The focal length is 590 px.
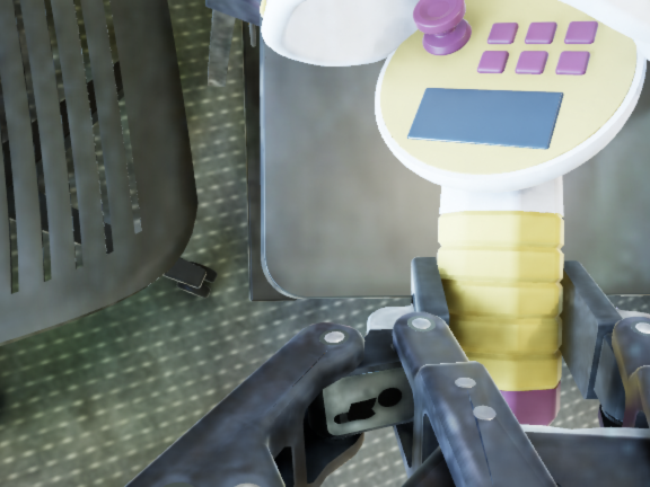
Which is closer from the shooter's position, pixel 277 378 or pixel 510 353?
pixel 277 378

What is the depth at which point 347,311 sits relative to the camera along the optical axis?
3.247 ft

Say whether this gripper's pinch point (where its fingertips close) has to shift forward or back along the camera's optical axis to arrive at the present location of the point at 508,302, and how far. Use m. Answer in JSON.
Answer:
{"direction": "back", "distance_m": 0.027}

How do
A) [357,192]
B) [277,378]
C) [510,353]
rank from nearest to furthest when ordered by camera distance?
[277,378]
[510,353]
[357,192]

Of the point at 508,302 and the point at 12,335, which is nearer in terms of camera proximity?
the point at 508,302

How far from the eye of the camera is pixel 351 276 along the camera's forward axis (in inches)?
11.79

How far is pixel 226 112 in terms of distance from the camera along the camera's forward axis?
3.246ft

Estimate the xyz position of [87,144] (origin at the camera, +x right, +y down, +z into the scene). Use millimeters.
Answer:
(-207, -87, 536)

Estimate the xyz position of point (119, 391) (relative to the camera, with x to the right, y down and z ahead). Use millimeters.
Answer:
(-305, 221, 905)

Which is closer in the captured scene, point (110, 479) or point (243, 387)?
point (243, 387)

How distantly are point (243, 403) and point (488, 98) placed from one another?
0.309 feet

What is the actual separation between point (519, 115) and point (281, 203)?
172mm

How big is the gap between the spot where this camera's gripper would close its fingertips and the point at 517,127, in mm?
51

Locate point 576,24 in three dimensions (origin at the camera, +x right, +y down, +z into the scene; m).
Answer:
(0.063, -0.055, 0.145)

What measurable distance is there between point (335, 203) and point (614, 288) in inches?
6.69

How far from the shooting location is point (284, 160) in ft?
0.983

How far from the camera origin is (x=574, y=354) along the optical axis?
145 mm

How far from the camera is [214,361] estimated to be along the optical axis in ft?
3.076

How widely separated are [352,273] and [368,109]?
0.087 metres

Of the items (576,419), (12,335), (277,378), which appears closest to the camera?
(277,378)

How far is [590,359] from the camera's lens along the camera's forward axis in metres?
0.134

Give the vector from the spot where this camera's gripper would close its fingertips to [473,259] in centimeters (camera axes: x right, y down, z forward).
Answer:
(-1.1, -0.9, -2.2)

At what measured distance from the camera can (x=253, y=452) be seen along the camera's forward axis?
91 mm

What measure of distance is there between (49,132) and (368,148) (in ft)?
1.146

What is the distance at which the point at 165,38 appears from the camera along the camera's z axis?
57.2 cm

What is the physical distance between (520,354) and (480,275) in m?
0.022

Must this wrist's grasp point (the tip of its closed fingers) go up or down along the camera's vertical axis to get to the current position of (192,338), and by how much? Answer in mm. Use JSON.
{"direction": "down", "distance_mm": 135}
